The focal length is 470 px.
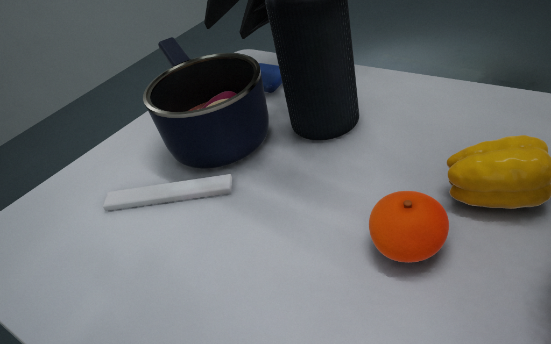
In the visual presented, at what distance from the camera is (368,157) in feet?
1.921

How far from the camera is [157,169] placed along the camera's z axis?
657 millimetres

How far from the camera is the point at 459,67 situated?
213.6 centimetres

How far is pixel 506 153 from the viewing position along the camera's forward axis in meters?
0.446

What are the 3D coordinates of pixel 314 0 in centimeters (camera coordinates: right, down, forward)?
(4.3, -18.9, 51.3)

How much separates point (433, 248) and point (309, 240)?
5.17 inches

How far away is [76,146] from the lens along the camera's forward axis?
7.458 ft

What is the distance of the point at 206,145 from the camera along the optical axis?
59.5 centimetres

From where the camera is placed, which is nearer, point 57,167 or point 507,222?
point 507,222

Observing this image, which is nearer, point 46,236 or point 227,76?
point 46,236

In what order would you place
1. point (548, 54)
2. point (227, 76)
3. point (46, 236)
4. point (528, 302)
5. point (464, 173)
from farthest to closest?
1. point (548, 54)
2. point (227, 76)
3. point (46, 236)
4. point (464, 173)
5. point (528, 302)

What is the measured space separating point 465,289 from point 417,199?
9.0cm

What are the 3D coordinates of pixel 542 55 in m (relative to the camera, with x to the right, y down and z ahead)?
(1.189, -0.521, 2.078)

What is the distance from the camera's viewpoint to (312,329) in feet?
1.365

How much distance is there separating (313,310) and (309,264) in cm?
5.5

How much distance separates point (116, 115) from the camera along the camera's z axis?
2438 mm

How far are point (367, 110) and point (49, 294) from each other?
1.526 ft
